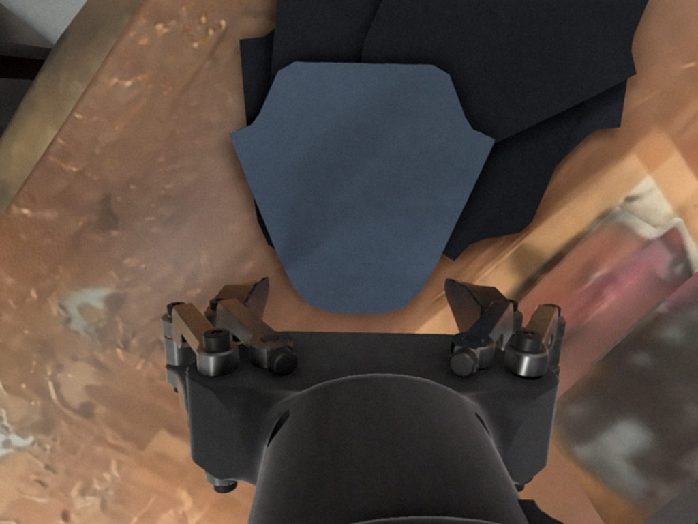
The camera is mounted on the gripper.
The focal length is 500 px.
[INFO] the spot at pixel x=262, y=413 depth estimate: 0.107 meters
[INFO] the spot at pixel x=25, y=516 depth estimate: 0.296 meters
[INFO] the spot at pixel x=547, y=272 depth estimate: 0.252 meters
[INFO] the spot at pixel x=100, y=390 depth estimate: 0.270 meters
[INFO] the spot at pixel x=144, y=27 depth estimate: 0.214 meters
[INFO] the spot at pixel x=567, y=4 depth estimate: 0.201 meters
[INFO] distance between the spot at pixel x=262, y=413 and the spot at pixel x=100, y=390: 0.203 meters
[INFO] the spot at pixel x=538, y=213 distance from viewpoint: 0.245 meters
